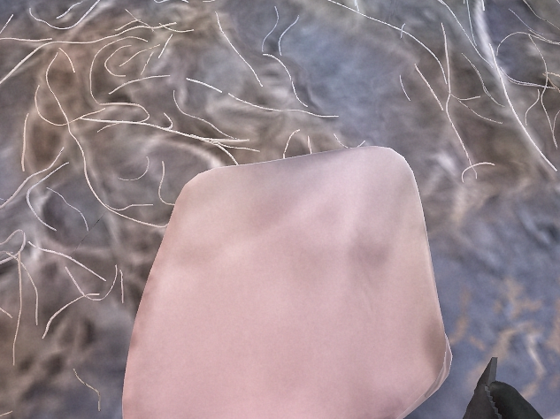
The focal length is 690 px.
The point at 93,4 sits 36.5 centimeters from the gripper's fingertips.
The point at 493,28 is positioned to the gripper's right.
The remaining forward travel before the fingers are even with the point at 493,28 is 35.2 centimeters.
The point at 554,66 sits 38.9 centimeters from the gripper's fingertips.
